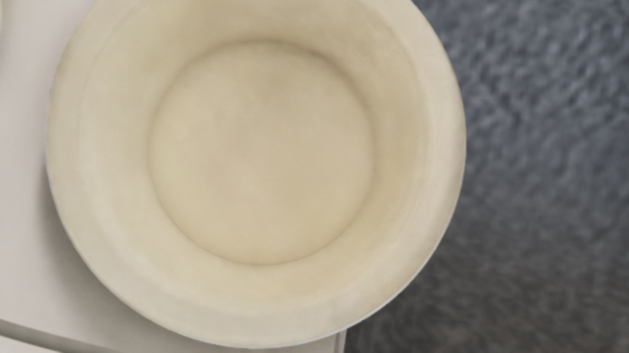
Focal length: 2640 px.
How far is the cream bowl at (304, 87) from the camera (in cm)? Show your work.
True size ≈ 16.0 cm
Opposite edges: (44, 140), (466, 140)
Size in the image = 466 - 44 = 422 px
Depth = focal length · true size / size in the image = 2640 · 16.0 / 422 = 100.1 cm
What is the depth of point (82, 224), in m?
0.998
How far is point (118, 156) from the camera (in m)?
1.028
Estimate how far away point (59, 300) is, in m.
1.033
